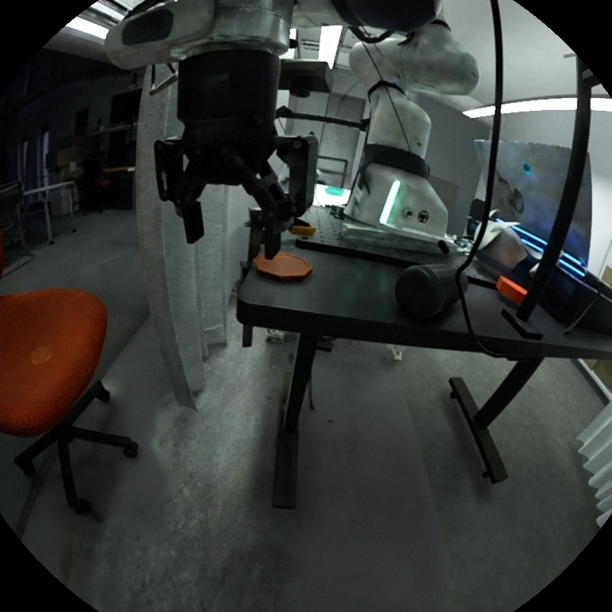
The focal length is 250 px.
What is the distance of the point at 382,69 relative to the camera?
29.0 cm

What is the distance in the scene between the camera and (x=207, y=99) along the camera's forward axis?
112 millimetres

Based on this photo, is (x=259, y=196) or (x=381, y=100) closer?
(x=259, y=196)

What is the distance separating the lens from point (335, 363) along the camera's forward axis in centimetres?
132.8

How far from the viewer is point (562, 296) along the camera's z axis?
0.317m

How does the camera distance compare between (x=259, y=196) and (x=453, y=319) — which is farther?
(x=453, y=319)

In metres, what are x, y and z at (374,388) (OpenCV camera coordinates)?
(0.348, 0.417, 1.210)

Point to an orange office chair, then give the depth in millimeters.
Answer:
(68, 331), 422 millimeters

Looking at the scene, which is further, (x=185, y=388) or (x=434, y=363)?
(x=434, y=363)

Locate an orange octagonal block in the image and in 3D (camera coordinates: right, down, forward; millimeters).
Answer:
(278, 271), at (-28, -36, 261)

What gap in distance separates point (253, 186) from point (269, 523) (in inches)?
35.59

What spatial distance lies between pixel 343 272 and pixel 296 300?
0.098 metres

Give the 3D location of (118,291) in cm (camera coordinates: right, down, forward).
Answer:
(-139.2, -10.9, 153.3)

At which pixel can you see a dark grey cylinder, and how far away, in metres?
[427,292], 0.211 metres

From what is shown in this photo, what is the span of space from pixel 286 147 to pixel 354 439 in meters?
1.055

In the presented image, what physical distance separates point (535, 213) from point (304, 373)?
0.747m

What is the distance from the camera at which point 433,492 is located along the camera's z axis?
73.3 centimetres

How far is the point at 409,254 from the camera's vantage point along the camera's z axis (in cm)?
39.1

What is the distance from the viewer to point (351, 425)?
3.298 ft

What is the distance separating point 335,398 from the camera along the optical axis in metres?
1.126
